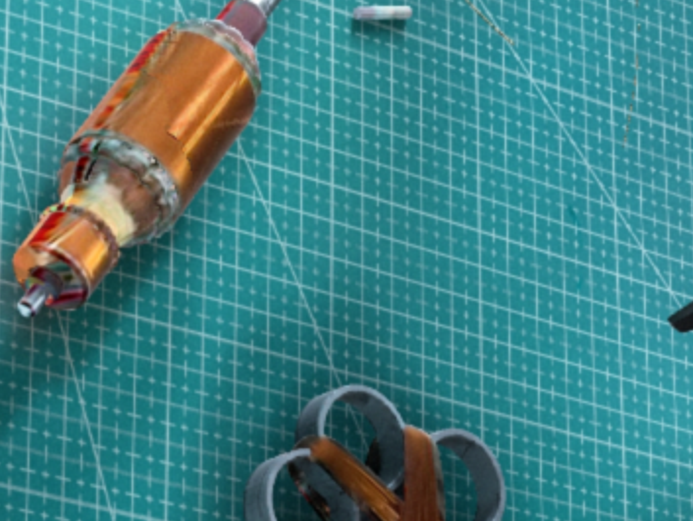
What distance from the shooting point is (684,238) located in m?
1.028

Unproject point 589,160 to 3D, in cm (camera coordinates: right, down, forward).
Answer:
(6.6, -2.7, 101.2)

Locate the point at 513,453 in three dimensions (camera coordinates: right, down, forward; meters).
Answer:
(0.043, 0.050, 0.961)

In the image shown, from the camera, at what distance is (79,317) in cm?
88.3

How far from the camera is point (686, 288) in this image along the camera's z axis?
1022mm

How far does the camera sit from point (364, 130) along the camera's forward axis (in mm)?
960

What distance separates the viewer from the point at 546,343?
3.217ft

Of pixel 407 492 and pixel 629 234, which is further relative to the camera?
pixel 629 234

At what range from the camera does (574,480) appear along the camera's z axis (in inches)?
38.26

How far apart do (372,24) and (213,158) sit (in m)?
0.100

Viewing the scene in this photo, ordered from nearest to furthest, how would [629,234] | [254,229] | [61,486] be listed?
[61,486]
[254,229]
[629,234]

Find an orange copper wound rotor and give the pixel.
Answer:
(81,236)

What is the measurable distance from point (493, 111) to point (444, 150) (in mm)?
24

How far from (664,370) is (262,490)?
166mm

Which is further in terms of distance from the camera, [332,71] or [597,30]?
[597,30]

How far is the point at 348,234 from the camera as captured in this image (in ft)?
3.103

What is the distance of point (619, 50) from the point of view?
1.033 m

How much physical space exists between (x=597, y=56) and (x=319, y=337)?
14.5 centimetres
